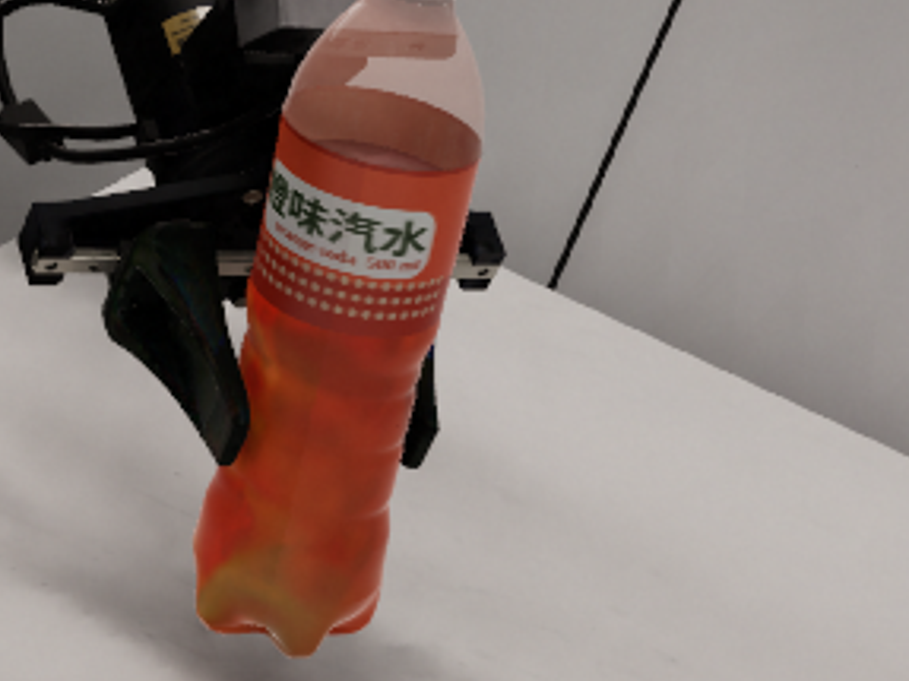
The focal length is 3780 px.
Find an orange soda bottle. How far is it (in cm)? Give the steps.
Position in the image: (292, 502)
Opposite edges: (247, 280), (439, 325)
Size in the image = sqrt((439 - 247)^2 + (325 - 280)^2) = 197 px
Actual size: about 6.1 cm
Distance from the camera = focal length * actual size / size in the image = 3780 * 6.1 / 197 = 117.0 cm
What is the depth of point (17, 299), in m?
1.500
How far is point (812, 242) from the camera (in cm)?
185.3
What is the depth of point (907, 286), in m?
1.845
